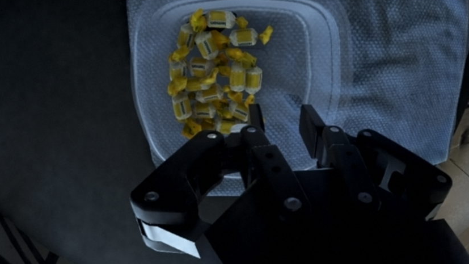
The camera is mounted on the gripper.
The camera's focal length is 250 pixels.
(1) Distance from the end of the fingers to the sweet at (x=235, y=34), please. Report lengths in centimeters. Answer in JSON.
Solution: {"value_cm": 8.4}
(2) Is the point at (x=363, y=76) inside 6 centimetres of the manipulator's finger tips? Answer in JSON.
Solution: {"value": false}
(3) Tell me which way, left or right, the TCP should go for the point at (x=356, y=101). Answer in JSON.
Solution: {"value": "right"}
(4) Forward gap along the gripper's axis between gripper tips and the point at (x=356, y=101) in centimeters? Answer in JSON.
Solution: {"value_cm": 7.7}
